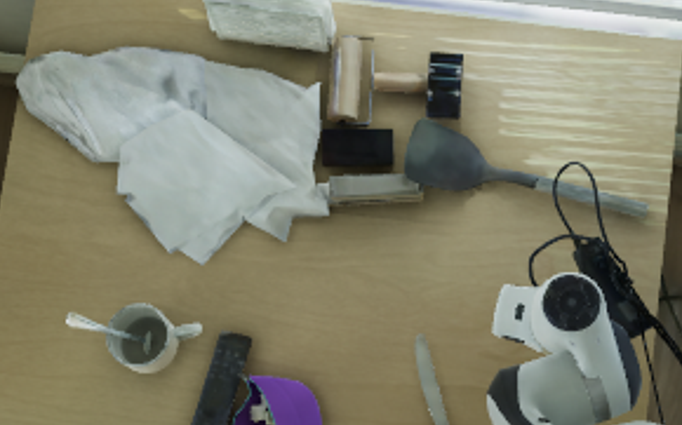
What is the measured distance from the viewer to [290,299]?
8.539ft

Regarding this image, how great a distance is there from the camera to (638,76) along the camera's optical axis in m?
2.637

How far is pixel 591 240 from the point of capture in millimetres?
2363

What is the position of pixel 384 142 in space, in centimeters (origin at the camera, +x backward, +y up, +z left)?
(-262.2, 9.6, -5.9)

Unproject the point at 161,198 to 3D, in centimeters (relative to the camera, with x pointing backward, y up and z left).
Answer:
(-261.6, 1.9, 24.3)

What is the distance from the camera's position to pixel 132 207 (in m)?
2.623

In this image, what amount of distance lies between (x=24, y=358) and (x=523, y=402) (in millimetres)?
754

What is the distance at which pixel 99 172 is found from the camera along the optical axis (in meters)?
2.654

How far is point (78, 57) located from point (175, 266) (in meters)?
0.322

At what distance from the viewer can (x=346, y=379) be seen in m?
2.576

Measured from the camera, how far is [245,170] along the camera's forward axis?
2604mm

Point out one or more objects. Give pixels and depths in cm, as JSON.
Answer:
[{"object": "butter knife", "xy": [424, 358], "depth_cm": 257.3}]

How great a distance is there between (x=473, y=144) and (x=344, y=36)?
0.764ft

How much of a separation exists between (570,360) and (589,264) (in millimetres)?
195

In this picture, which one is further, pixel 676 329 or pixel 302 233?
pixel 676 329

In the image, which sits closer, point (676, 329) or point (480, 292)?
point (480, 292)

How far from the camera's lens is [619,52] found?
264.6 cm
